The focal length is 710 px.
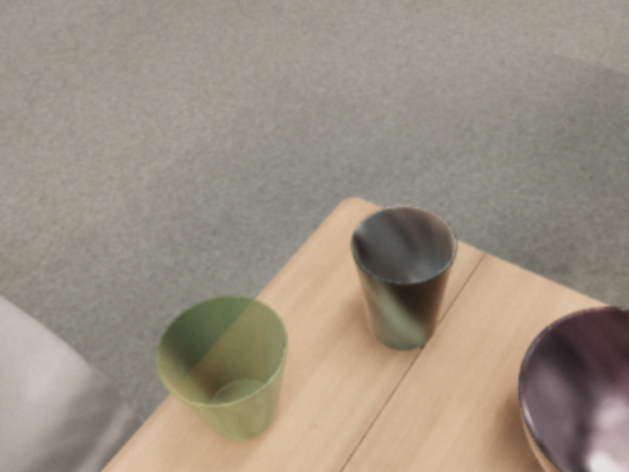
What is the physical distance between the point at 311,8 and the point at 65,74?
2.008 ft

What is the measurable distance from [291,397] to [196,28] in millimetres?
1398

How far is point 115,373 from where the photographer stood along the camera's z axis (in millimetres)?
1102

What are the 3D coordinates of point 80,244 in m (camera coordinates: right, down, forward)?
(-0.421, 0.015, 1.294)

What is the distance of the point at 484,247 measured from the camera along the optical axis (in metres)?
1.21

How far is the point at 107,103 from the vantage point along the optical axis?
157.4cm

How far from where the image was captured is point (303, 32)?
5.587 feet

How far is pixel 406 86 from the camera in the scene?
1.53 m

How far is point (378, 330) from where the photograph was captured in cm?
54.1

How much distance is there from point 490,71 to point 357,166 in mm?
417

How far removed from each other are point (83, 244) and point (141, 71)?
530 millimetres

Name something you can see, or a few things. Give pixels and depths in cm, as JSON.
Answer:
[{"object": "dark purple bowl", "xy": [608, 376], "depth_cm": 49.9}, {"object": "dark cup", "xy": [392, 295], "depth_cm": 48.8}]

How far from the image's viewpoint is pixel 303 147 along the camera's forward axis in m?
1.42

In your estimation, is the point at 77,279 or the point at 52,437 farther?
the point at 77,279

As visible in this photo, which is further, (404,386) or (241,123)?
(241,123)

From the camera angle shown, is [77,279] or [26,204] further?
[26,204]

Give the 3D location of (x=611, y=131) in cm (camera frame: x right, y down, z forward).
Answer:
(59.1, -20.9, 137.8)

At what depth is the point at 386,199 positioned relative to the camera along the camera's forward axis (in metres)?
1.30
